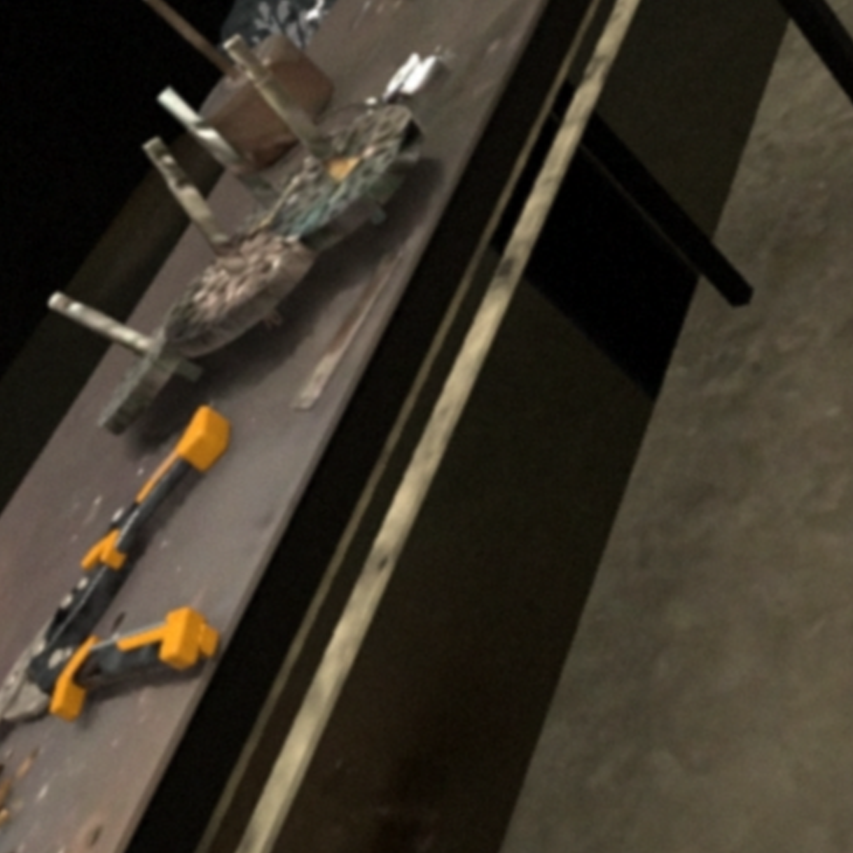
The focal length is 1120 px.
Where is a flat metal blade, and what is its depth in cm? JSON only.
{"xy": [379, 276], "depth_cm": 68.9}
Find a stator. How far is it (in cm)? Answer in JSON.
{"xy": [365, 181], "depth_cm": 68.1}
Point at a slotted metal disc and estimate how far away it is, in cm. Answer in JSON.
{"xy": [223, 297], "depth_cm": 71.4}
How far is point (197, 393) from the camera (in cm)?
78.8
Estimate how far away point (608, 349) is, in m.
1.741
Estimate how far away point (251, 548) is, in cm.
59.1
